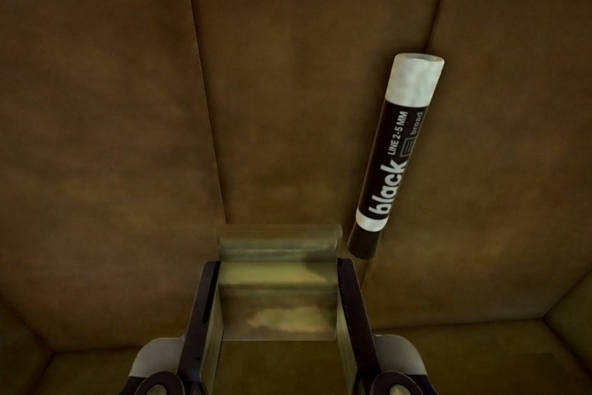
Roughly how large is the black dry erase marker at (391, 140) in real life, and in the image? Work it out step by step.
True size ≈ 9.0 cm
Edge pixels: (363, 228), (421, 53)
Apparent size = √((421 - 363)² + (228 - 53)²) = 184 px
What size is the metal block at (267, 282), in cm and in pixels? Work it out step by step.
True size ≈ 4.1 cm
Edge pixels: (218, 282), (337, 282)
Apparent size = 337 - 218 = 119 px
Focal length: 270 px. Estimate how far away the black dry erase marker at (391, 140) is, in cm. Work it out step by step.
Distance from the camera = focal length · true size / apparent size = 270 · 9.0 / 184 = 13.2 cm
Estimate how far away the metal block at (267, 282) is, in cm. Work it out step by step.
Distance from the camera = focal length · true size / apparent size = 270 · 4.1 / 119 = 9.3 cm
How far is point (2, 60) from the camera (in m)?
0.112
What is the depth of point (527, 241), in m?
0.192
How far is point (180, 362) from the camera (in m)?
0.072
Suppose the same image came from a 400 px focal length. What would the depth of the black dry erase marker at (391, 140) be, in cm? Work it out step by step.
Distance from the camera = focal length · true size / apparent size = 400 · 9.0 / 184 = 19.6 cm
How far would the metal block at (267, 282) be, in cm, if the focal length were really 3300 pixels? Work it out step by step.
Distance from the camera = focal length · true size / apparent size = 3300 · 4.1 / 119 = 113.7 cm
